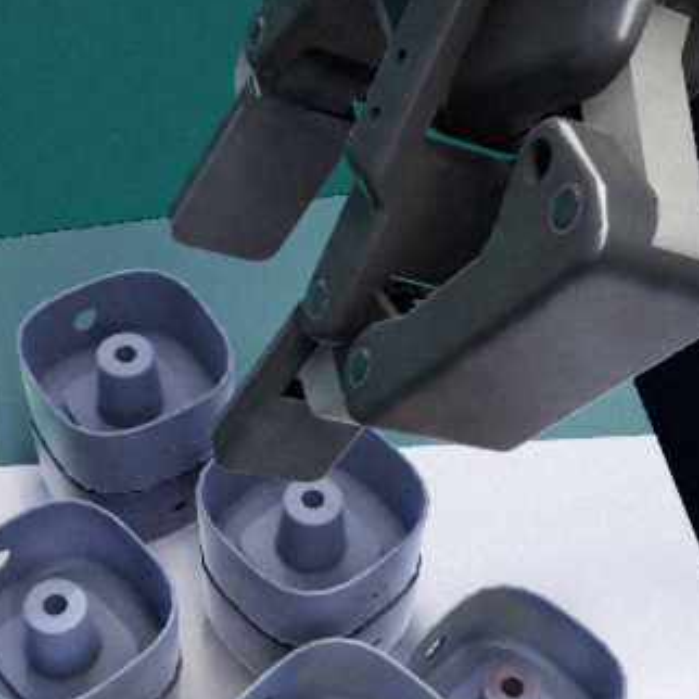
<question>What is the distance between the camera and point (129, 417), in cm?</question>
<answer>Approximately 69 centimeters</answer>
<question>What is the distance between the camera and point (600, 511), in cm?</question>
<answer>Approximately 74 centimeters</answer>
<question>What is the distance between the camera and point (215, 695), in cm?</question>
<answer>Approximately 68 centimeters</answer>
<question>What is the distance between the camera and point (226, 354), in cm?</question>
<answer>Approximately 69 centimeters</answer>
<question>What is the distance between the camera and point (94, 563), in cm?</question>
<answer>Approximately 66 centimeters</answer>
<question>What is the distance between the camera and point (168, 365), in cm?</question>
<answer>Approximately 72 centimeters</answer>
<question>How far would I have to move to get from point (94, 563) to point (215, 695) in a straight line, in cm?</question>
<answer>Approximately 8 centimeters</answer>
